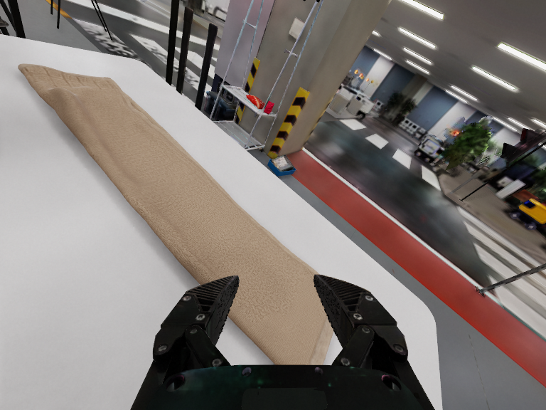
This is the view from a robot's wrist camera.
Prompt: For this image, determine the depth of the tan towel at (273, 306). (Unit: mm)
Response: 299 mm

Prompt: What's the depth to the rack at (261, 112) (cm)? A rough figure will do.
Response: 186 cm

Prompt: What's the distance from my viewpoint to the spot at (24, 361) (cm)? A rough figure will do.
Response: 18 cm

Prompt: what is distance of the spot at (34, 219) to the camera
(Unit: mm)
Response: 256 mm

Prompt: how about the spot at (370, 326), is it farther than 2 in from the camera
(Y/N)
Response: Y

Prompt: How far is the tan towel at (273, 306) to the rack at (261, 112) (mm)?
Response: 1859 mm

